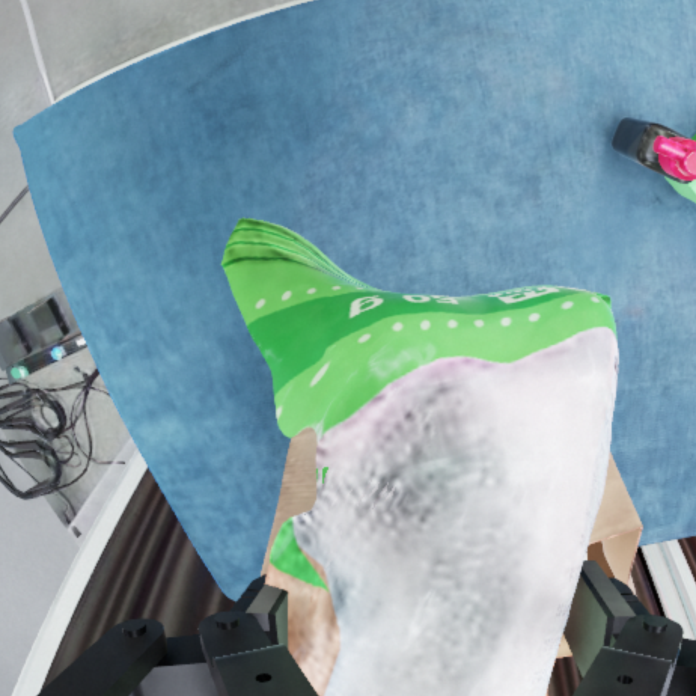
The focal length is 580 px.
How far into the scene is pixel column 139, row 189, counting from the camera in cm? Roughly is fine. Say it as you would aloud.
Forty-six centimetres.
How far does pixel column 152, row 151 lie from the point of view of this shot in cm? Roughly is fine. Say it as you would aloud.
Forty-five centimetres.
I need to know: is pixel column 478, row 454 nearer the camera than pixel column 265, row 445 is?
Yes.
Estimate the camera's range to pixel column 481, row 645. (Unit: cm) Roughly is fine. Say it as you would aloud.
Ten centimetres.
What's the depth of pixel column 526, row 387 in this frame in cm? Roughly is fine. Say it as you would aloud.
Ten centimetres.
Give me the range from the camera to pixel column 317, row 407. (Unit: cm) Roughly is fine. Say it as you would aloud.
Eleven centimetres.
